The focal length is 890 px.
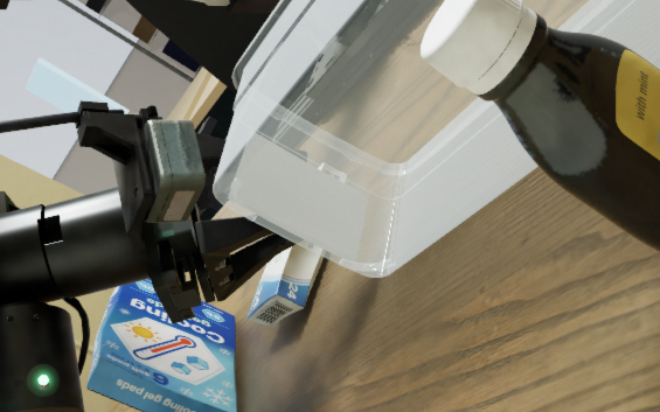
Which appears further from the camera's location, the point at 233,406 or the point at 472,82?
the point at 233,406

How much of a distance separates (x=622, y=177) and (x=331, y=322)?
1.058ft

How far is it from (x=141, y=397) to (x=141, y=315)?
0.098 m

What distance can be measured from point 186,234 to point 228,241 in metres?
0.024

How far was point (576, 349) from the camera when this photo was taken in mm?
317

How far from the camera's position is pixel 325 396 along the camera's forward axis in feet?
1.639

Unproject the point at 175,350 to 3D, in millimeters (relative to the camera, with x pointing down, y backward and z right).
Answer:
(108, -658, -115)

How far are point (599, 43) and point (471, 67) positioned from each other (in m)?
0.042

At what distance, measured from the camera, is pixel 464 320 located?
0.402 m

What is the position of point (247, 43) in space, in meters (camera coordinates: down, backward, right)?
(-0.393, -2.148, -0.201)

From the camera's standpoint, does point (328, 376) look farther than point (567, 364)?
Yes

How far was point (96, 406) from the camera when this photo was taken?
42.99 inches

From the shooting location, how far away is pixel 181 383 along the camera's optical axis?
618mm

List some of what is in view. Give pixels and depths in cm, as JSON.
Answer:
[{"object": "black bottle", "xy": [560, 93], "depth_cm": 25.2}]

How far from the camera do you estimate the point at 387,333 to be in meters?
0.470

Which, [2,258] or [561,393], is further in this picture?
[2,258]

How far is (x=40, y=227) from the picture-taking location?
50.2 cm

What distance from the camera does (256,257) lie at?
531 millimetres
